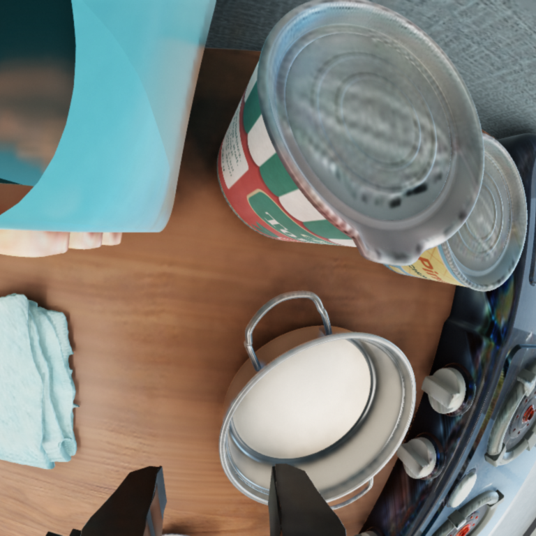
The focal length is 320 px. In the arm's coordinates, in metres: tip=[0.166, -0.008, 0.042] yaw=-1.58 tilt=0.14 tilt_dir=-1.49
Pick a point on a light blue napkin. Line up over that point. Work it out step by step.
Light blue napkin: at (21, 400)
Going straight down, the gripper lands at: (206, 416)
Error right in the picture: about -0.094 m
Error up in the picture: about 0.012 m
Picture right, in the arm's axes = (cos(yaw), sin(yaw)) = (cos(-1.58), sin(-1.58)) = (-0.009, -1.000)
Picture up, in the arm's axes = (-sin(yaw), cos(yaw)) = (1.000, -0.009)
Move = error right * picture right + error up * picture up = -0.094 * (-0.009, -1.000) + 0.012 * (1.000, -0.009) = (0.013, 0.094) m
Target = tip + move = (0.166, -0.008) + (0.013, 0.094) = (0.179, 0.086) m
Length of the move = sqrt(0.013^2 + 0.094^2) = 0.095 m
Lined up before moving (within 0.02 m)? 0.095 >= 0.02, so no
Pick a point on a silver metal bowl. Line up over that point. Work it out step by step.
Silver metal bowl: at (347, 430)
Going straight down, the gripper lands at: (206, 416)
Error right in the picture: about 0.082 m
Error up in the picture: about -0.021 m
Picture right, in the arm's axes = (cos(yaw), sin(yaw)) = (cos(-1.58), sin(-1.58)) = (-0.009, -1.000)
Picture up, in the arm's axes = (-sin(yaw), cos(yaw)) = (1.000, -0.009)
Move = error right * picture right + error up * picture up = 0.082 * (-0.009, -1.000) + (-0.021) * (1.000, -0.009) = (-0.022, -0.082) m
Target = tip + move = (0.166, -0.008) + (-0.022, -0.082) = (0.144, -0.090) m
Length of the move = sqrt((-0.022)^2 + (-0.082)^2) = 0.085 m
Lined up before moving (within 0.02 m)? 0.085 >= 0.02, so no
